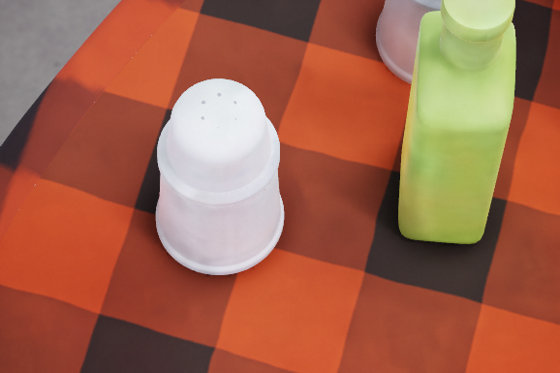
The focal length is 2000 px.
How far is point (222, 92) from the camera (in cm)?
61.1
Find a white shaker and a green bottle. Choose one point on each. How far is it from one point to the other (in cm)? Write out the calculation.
White shaker: at (222, 183), depth ≈ 61.6 cm
Green bottle: at (480, 50), depth ≈ 58.4 cm
Gap in the image plane ≈ 8.6 cm
Depth gap = 61.6 - 58.4 = 3.2 cm
Straight-line distance = sqrt(gap in the image plane^2 + depth gap^2) = sqrt(8.6^2 + 3.2^2) = 9.2 cm
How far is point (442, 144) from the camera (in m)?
0.61
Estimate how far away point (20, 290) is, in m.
0.66
